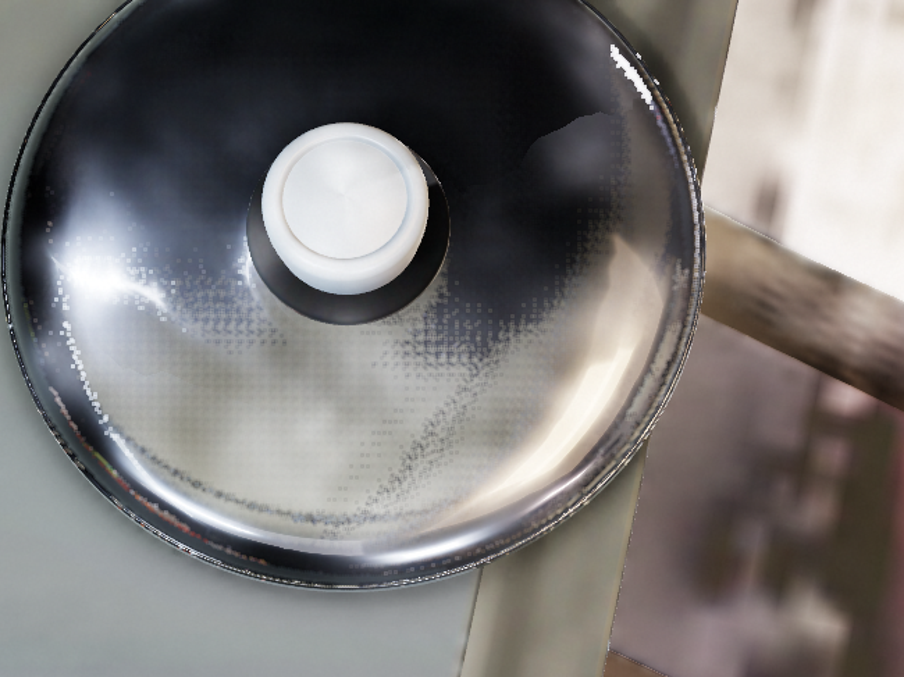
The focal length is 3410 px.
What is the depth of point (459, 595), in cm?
54.9
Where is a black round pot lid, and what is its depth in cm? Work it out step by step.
Location: (239, 196)
Endpoints: (3, 296), (701, 296)
Span in the image = 701 - 3 = 698 px
True span: about 11.4 cm
Distance = focal length * true span / span in the image = 3410 * 11.4 / 698 = 55.7 cm
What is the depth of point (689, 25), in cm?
57.3
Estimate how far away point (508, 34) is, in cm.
56.1
